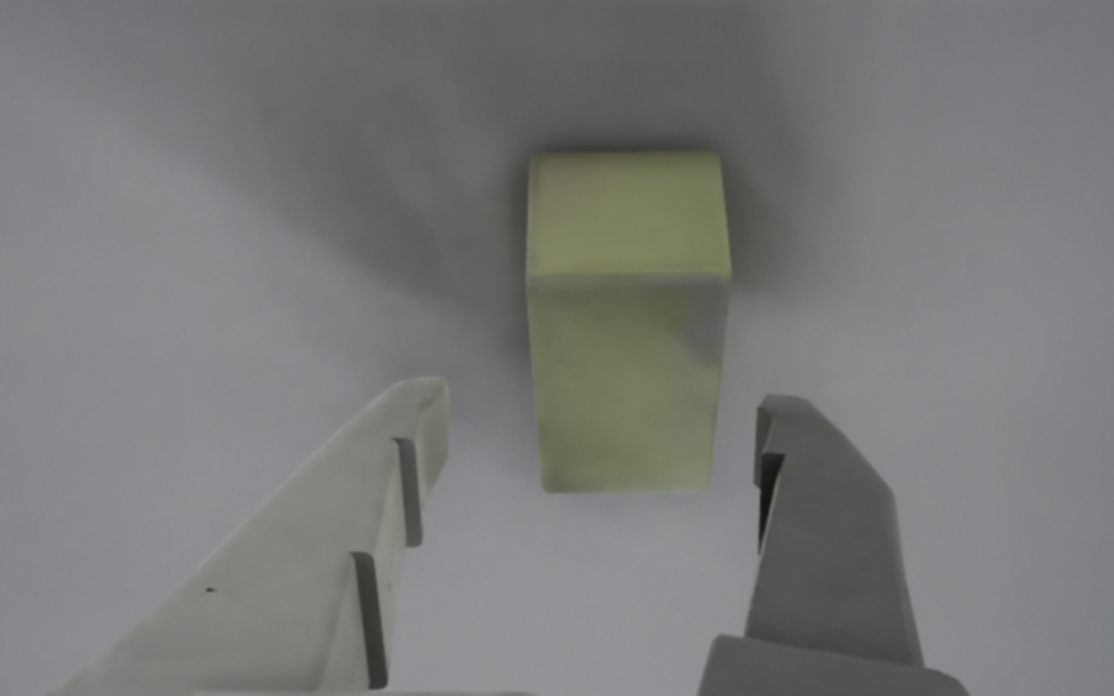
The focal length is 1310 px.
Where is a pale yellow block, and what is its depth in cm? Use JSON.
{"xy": [628, 361], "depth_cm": 14.2}
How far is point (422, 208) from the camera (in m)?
0.151
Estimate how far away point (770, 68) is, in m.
0.135
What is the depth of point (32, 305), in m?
0.165
